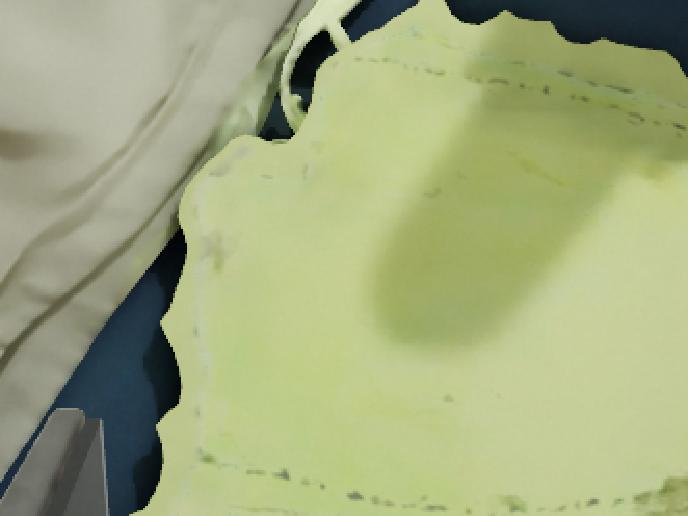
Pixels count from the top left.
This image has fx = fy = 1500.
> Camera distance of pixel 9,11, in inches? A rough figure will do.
It's about 18 inches away.
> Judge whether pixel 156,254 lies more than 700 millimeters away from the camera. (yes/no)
No.
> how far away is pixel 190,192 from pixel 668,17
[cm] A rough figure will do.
They're about 17 centimeters apart.
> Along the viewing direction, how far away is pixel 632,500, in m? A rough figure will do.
Roughly 0.46 meters from the viewpoint.
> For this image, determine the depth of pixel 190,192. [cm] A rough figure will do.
It's roughly 48 centimeters from the lens.
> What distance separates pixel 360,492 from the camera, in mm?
Somewhere near 466 millimeters.
